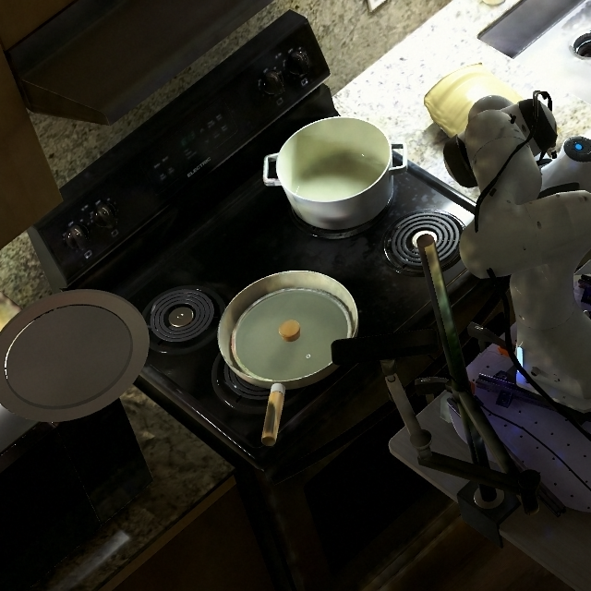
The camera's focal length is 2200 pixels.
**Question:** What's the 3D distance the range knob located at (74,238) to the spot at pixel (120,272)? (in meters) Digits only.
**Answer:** 0.20

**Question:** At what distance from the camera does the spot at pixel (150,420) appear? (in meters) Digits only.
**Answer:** 4.50

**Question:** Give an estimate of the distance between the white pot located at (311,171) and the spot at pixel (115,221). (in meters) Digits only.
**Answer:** 0.49

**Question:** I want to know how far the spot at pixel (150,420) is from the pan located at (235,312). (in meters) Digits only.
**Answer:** 0.28

